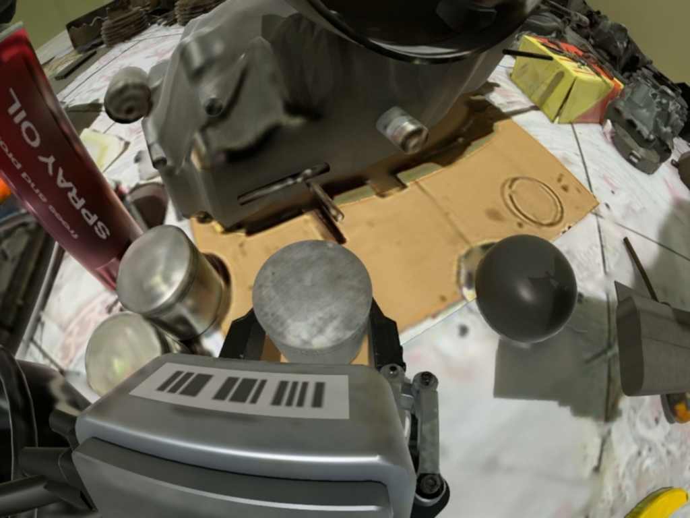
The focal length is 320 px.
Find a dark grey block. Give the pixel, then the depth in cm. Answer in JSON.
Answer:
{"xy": [645, 320], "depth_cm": 6.5}

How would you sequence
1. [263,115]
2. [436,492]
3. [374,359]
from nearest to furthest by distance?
[436,492], [374,359], [263,115]

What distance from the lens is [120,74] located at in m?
0.17

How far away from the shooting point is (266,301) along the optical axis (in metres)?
0.14

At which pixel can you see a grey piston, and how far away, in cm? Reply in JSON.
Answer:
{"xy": [327, 280], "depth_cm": 13.9}

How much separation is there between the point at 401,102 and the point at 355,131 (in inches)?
1.54

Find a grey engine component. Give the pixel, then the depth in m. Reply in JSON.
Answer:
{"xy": [649, 107], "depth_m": 0.255}

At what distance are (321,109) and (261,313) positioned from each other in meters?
0.11

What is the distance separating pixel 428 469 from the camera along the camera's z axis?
0.08 meters

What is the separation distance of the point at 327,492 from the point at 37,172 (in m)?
0.20

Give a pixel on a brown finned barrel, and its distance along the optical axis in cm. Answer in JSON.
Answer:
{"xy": [122, 29], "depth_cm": 52.0}

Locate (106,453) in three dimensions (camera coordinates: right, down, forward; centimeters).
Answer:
(-2.6, 2.1, 2.3)

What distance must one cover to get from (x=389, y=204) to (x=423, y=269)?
0.06 m

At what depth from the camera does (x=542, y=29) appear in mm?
458

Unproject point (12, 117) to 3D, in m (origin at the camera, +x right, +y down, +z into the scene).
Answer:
(-0.160, -0.068, 0.083)

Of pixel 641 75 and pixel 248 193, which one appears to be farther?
pixel 641 75

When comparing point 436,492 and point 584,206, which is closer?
point 436,492

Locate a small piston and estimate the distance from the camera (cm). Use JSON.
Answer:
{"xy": [177, 268], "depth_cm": 16.4}

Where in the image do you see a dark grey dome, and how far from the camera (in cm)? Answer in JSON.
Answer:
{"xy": [527, 278], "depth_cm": 17.7}

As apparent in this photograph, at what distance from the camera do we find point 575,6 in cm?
47.3

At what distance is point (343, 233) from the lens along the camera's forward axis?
236mm

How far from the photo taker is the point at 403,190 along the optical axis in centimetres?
25.8

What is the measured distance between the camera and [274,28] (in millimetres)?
135
